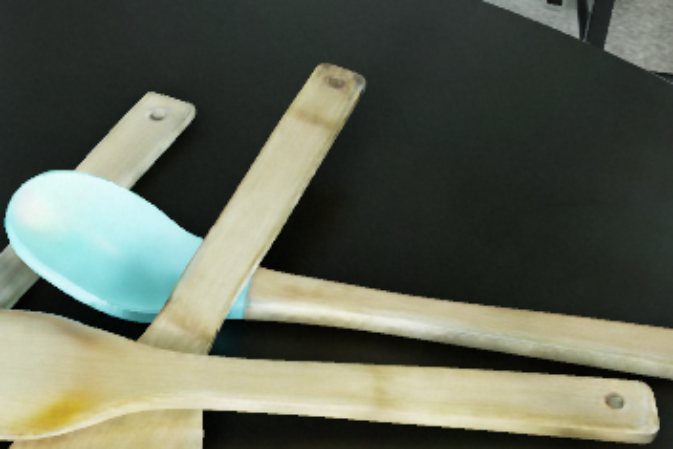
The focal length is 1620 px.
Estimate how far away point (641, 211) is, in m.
0.74
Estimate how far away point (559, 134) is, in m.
0.78
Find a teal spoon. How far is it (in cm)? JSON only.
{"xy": [547, 339], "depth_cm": 63.6}
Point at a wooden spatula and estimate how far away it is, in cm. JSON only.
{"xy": [325, 115], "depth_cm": 71.3}
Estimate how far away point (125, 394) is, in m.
0.57
